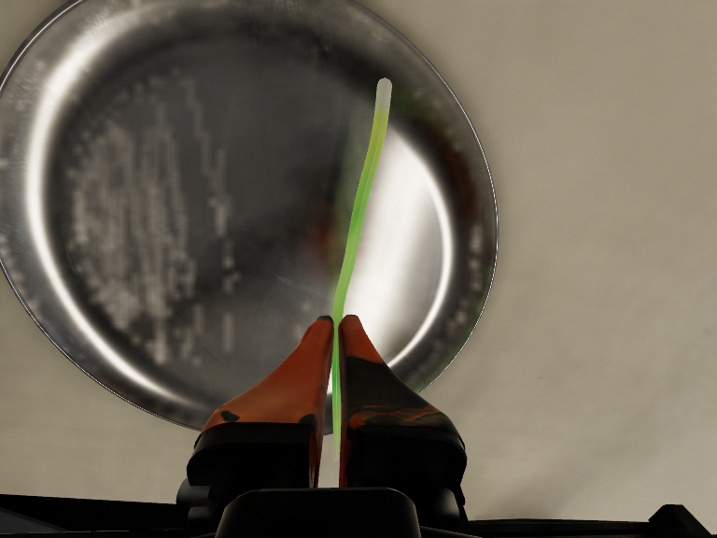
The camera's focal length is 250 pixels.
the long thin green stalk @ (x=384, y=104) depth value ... 8.1 centimetres
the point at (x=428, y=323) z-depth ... 17.4 centimetres
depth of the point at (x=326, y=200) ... 13.8 centimetres
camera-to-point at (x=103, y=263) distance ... 14.3 centimetres
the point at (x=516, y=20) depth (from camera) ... 11.4 centimetres
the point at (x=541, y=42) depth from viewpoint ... 11.8 centimetres
